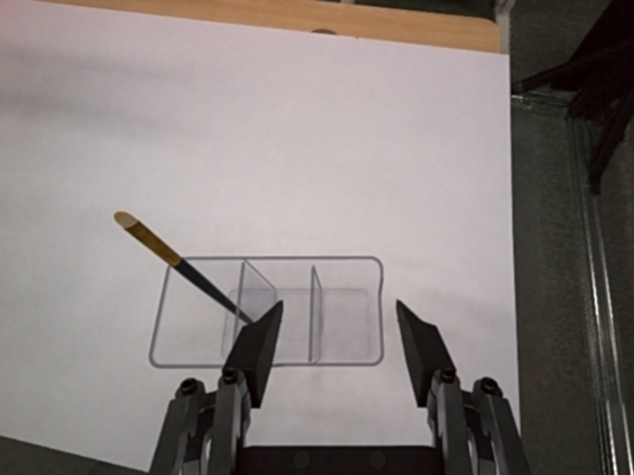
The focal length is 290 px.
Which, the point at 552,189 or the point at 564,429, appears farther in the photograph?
the point at 552,189

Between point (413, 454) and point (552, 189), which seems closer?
point (413, 454)

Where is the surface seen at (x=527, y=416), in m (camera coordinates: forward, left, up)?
(0.782, -0.594, -0.503)

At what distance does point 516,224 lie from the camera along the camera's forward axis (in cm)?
98.4

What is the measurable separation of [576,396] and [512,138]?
0.91 metres

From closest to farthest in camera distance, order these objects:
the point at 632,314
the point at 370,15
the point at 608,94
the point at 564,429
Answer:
the point at 370,15
the point at 564,429
the point at 632,314
the point at 608,94

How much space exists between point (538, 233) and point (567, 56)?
3.014 feet

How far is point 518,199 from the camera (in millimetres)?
1016

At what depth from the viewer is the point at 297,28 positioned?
43.0 centimetres

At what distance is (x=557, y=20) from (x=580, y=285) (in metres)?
1.31

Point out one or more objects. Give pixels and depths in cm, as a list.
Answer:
- brush (175, 259): 17.2 cm

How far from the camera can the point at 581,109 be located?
1.04 metres

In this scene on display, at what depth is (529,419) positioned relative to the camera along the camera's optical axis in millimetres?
779

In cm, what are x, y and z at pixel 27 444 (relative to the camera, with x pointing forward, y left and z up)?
(86.8, 78.7, -56.9)

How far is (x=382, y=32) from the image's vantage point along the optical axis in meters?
0.42

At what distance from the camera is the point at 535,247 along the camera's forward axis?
94.9 centimetres

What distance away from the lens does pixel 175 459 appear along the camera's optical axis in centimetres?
7.5

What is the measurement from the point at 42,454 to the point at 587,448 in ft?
4.86
